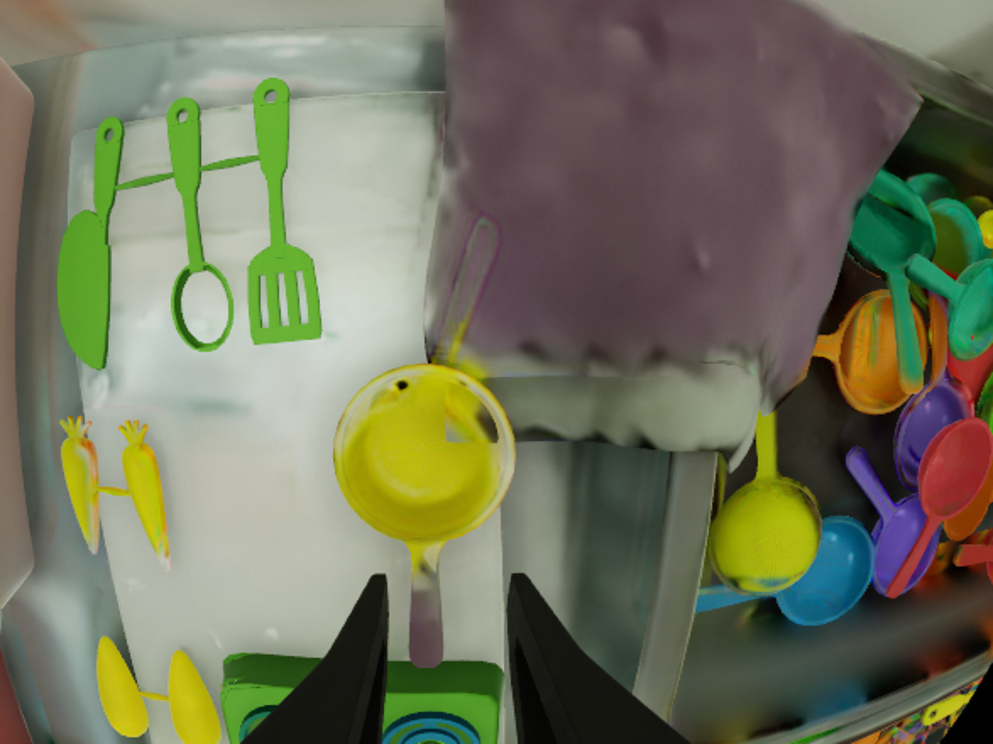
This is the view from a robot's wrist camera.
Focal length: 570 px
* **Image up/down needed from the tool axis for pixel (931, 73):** Up
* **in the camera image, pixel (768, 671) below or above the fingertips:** Below
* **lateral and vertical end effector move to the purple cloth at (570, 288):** Right 29 millimetres; up 61 millimetres
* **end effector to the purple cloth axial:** 37 millimetres
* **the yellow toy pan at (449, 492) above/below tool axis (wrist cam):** Up 2 millimetres
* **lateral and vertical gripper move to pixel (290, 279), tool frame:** Left 42 millimetres; up 56 millimetres
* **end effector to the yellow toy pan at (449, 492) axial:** 33 millimetres
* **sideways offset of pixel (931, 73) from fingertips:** Right 154 millimetres
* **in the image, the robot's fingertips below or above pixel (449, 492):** Below
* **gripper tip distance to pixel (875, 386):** 165 millimetres
